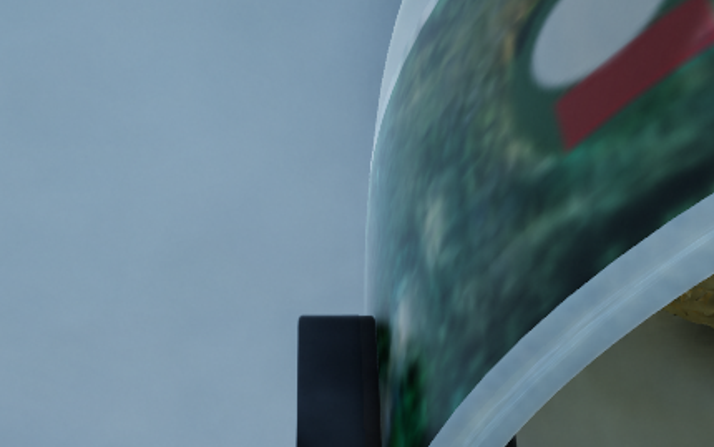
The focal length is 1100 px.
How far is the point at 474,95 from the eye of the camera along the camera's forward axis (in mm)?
85

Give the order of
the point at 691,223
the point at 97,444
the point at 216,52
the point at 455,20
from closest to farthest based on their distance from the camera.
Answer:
1. the point at 691,223
2. the point at 455,20
3. the point at 216,52
4. the point at 97,444

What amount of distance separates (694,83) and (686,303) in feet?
0.36

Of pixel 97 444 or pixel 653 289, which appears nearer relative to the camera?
pixel 653 289

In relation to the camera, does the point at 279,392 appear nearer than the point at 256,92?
No

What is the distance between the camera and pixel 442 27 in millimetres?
98

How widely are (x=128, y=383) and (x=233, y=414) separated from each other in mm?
22

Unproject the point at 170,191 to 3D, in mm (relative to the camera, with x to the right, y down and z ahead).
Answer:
(-30, -5, 176)

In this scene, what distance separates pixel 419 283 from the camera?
0.08 metres

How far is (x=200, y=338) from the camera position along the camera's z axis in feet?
0.66

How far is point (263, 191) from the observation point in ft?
0.58

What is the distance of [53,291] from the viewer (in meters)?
0.19

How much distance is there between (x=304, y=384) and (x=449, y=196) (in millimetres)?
20

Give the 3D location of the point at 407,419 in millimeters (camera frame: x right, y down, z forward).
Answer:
(4, 14, 80)

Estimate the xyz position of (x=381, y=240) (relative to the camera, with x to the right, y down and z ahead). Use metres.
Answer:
(0.002, 0.001, 0.099)

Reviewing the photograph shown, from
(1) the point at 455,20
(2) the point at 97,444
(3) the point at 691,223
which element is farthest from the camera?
(2) the point at 97,444

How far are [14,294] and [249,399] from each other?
50 mm

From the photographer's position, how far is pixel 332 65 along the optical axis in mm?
161

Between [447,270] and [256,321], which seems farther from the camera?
[256,321]

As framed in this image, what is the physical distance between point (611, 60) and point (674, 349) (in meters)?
0.11

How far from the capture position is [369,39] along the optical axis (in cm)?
15.8

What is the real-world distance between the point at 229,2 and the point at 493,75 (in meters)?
0.08

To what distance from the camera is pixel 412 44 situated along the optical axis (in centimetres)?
10.6
